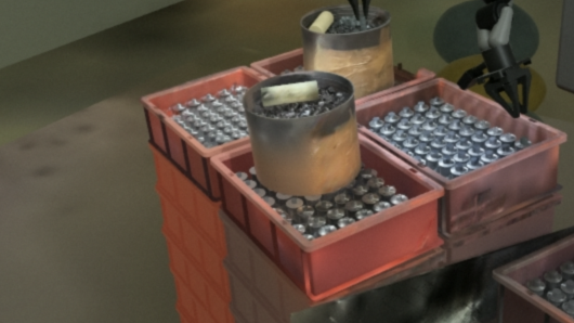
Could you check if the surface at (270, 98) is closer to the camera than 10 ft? Yes.
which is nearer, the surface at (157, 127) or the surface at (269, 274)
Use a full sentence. In the comparison between the surface at (157, 127) and the surface at (269, 274), the closer to the camera is the surface at (269, 274).
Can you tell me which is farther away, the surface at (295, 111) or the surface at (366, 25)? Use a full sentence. Given the surface at (295, 111) and the surface at (366, 25), the farther one from the lens is the surface at (366, 25).
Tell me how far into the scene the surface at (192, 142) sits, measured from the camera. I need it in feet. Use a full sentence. From where the picture was taken, the surface at (192, 142) is about 6 ft away.
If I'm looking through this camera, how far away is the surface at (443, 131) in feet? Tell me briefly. The surface at (443, 131) is at a depth of 6 ft.
